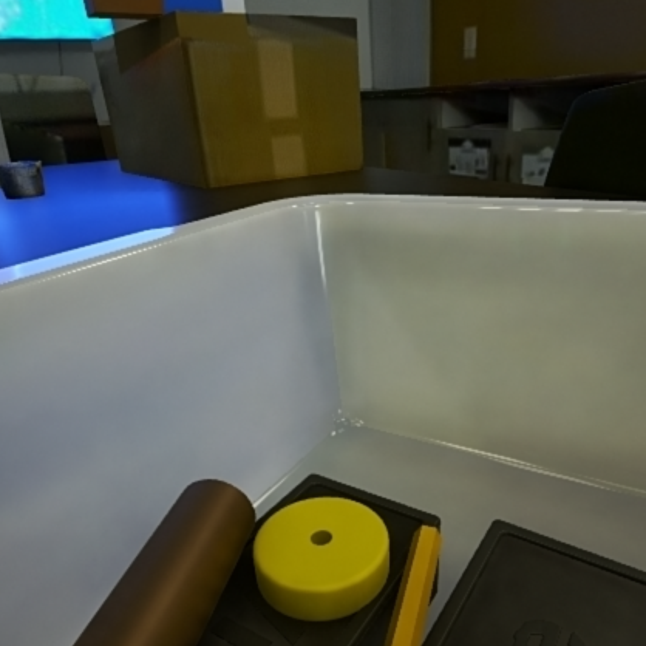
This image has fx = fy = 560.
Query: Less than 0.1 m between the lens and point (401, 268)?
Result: No
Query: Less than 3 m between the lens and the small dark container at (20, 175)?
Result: Yes
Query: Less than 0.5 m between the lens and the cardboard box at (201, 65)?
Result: No
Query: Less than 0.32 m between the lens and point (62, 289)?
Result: Yes
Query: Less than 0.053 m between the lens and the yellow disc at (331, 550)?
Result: No
